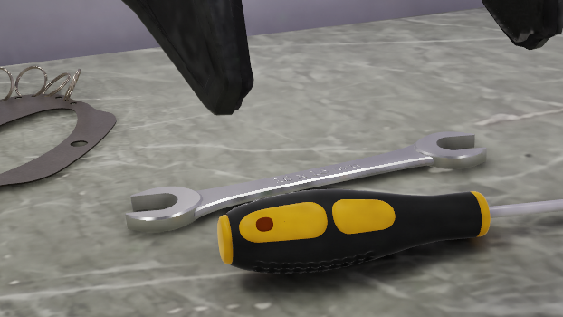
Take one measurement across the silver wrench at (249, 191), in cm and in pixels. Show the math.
Physical span ≈ 16.4 cm
Opposite edges: (126, 216), (477, 147)
Apparent span = √((477 − 126)² + (216 − 147)²) = 358 px
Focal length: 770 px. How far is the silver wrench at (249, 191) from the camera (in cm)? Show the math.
Distance = focal length × physical span / apparent span = 770 × 16.4 / 358 = 35.3 cm
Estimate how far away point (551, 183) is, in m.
0.348
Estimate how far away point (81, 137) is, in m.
0.416
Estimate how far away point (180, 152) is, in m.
0.397
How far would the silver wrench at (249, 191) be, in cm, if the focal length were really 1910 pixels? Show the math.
Distance = focal length × physical span / apparent span = 1910 × 16.4 / 358 = 87.5 cm
